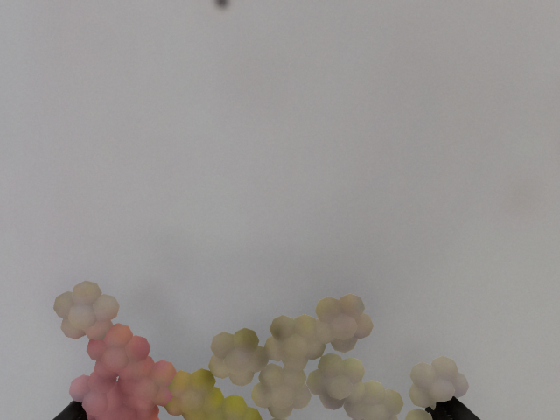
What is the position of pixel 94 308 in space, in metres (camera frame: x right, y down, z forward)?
(-0.041, 0.022, 0.081)

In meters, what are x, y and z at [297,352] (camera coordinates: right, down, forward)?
(0.004, 0.032, 0.084)

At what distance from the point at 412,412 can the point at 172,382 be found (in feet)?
0.191

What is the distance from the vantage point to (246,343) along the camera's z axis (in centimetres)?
8.5

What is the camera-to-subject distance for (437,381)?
8.9 centimetres

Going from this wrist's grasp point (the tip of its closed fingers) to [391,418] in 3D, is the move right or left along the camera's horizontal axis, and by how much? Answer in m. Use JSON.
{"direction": "right", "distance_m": 0.031}

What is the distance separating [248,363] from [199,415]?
0.059 ft

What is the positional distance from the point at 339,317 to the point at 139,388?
48mm

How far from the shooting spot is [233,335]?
0.285ft

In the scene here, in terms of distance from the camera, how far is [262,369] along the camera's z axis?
0.087 metres

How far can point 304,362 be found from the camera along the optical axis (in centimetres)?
8.7

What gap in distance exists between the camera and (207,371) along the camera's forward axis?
0.088 m

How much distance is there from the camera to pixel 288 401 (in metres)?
0.086

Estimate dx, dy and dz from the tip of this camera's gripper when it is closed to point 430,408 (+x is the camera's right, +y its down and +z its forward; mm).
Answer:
(41, -1, 1)

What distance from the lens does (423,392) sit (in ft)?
0.296

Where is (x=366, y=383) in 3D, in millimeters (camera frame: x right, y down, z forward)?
(21, 42, 91)

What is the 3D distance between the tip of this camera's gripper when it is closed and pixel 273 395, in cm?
1.1

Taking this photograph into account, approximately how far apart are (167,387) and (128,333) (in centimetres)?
1.6

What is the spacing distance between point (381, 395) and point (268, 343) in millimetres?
30

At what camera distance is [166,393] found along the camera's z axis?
86 mm
